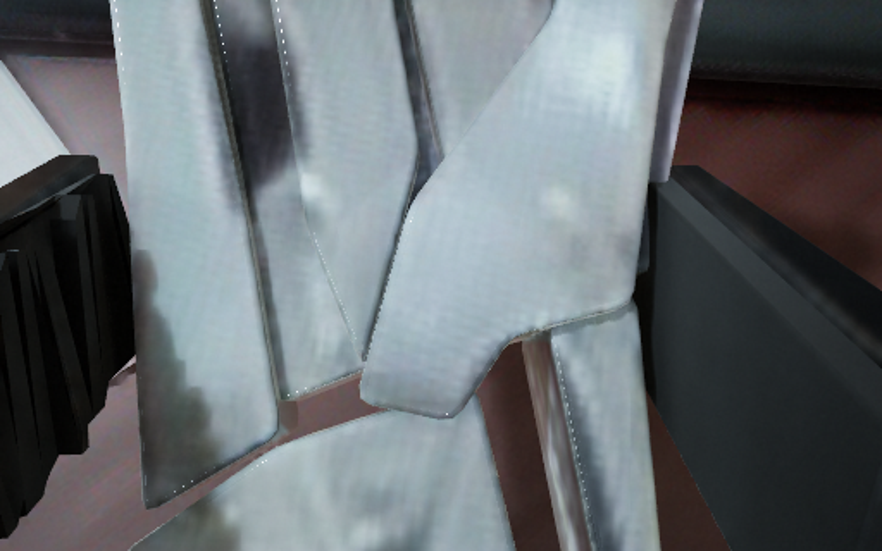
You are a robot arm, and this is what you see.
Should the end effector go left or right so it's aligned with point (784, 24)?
right
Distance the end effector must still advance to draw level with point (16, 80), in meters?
0.123 meters
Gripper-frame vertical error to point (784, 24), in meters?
up by 0.011 meters
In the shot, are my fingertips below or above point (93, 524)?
above
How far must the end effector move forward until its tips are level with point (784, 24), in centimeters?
12.2 centimeters
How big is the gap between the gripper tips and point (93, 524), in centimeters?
12.3 centimeters
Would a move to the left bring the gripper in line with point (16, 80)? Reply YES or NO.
YES
